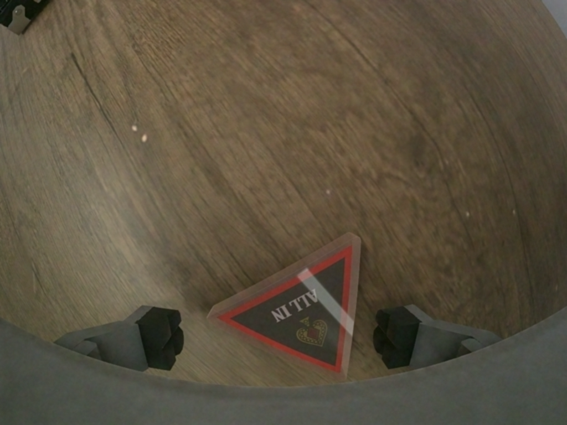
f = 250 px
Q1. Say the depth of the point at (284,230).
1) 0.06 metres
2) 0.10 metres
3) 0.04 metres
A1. 2)

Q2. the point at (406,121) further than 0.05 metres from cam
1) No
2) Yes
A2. 2)

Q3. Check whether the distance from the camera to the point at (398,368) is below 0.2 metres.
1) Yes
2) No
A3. 1)

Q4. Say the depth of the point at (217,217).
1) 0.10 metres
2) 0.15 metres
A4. 1)

